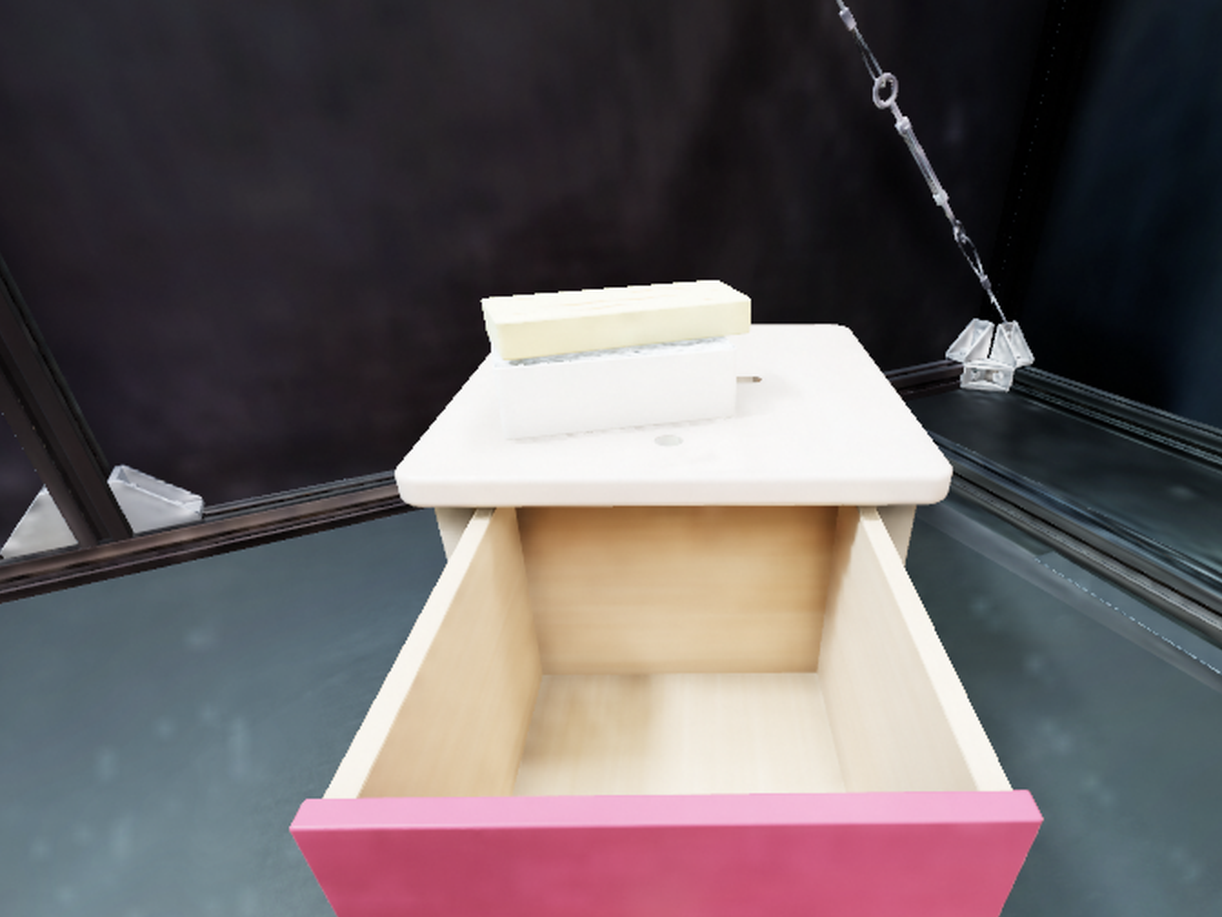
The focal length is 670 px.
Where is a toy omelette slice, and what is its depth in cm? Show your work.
Location: (651, 313)
Edges: (487, 330), (750, 308)
Size in pixels = sqrt((750 - 487)**2 + (330 - 308)**2) = 264 px
Real size ~ 7.6 cm
Distance from the camera = focal length * real size / size in pixels = 670 * 7.6 / 264 = 19.3 cm
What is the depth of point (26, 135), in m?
0.262
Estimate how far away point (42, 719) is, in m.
0.250
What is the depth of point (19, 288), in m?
0.281
